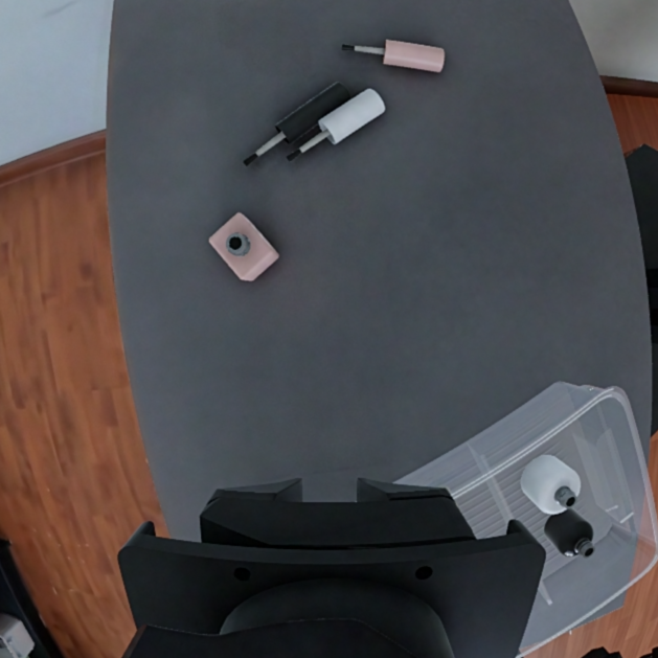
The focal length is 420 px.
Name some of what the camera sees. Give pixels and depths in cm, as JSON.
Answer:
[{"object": "black brush cap", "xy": [302, 117], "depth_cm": 23.8}, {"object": "white bottle", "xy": [548, 495], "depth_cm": 24.1}, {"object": "pink brush cap", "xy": [402, 57], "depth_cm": 23.5}, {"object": "white brush cap", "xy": [369, 101], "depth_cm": 23.5}, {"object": "black bottle", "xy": [560, 528], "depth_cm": 25.8}, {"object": "pink square bottle", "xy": [234, 236], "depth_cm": 22.0}]

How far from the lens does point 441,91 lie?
25.2 cm

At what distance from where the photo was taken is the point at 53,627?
3.654 feet

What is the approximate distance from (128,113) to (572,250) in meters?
0.341

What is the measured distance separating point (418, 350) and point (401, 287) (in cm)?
4.3

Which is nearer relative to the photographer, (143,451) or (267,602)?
(267,602)

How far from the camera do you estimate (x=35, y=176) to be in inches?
38.00

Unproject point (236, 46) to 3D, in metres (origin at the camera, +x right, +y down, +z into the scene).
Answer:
(-0.068, -0.203, 0.249)

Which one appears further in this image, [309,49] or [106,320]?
[106,320]

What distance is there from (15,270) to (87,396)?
17.46 inches

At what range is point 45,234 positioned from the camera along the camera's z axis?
3.220 ft

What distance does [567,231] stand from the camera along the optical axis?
261 millimetres

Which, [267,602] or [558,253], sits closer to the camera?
[267,602]

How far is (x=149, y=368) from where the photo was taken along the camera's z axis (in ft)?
0.884

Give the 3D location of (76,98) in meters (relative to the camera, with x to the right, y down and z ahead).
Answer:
(-0.547, -0.479, 0.683)

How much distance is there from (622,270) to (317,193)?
9.40 inches

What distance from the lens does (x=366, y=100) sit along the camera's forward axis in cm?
23.5

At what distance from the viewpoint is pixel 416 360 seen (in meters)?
0.269
